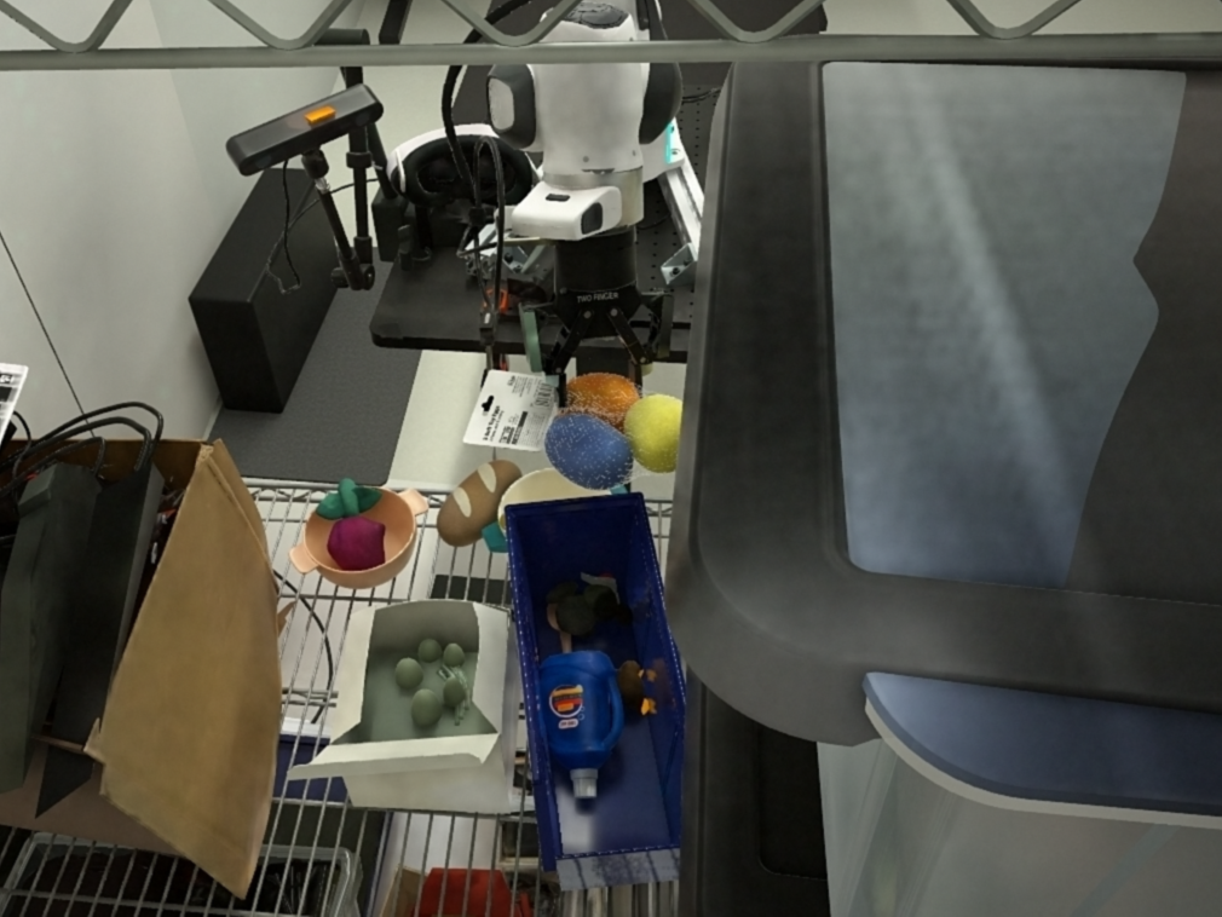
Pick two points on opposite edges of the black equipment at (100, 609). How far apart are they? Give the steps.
Actual size ≈ 21.9 cm
Opposite edges: (68, 742), (134, 472)
Size in pixels = √((134 − 68)² + (742 − 472)²) = 278 px
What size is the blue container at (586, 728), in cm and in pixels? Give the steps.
Actual size ≈ 12.6 cm
Opposite edges: (574, 652), (595, 797)
Size in pixels = √((595 − 574)² + (797 − 652)²) = 147 px
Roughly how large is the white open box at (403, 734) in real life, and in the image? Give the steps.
Actual size ≈ 18.4 cm
Opposite edges: (398, 807), (414, 600)
Size in pixels = √((414 − 398)² + (807 − 600)²) = 208 px
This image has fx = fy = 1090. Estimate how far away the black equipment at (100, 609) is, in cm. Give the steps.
Depth = focal length × actual size ÷ size in pixels = 1090 × 21.9 ÷ 278 = 85.9 cm
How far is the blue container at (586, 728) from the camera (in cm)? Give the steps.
Depth = focal length × actual size ÷ size in pixels = 1090 × 12.6 ÷ 147 = 93.4 cm
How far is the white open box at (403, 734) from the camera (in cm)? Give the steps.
Depth = focal length × actual size ÷ size in pixels = 1090 × 18.4 ÷ 208 = 96.4 cm
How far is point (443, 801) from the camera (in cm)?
96.1
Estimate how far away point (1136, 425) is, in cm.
46.5
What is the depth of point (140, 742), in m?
0.854
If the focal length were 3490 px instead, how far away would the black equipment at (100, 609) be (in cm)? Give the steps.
Depth = focal length × actual size ÷ size in pixels = 3490 × 21.9 ÷ 278 = 274.9 cm
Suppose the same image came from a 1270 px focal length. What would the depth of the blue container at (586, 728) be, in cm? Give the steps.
Depth = focal length × actual size ÷ size in pixels = 1270 × 12.6 ÷ 147 = 108.9 cm
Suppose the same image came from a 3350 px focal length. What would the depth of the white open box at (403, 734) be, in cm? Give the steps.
Depth = focal length × actual size ÷ size in pixels = 3350 × 18.4 ÷ 208 = 296.3 cm
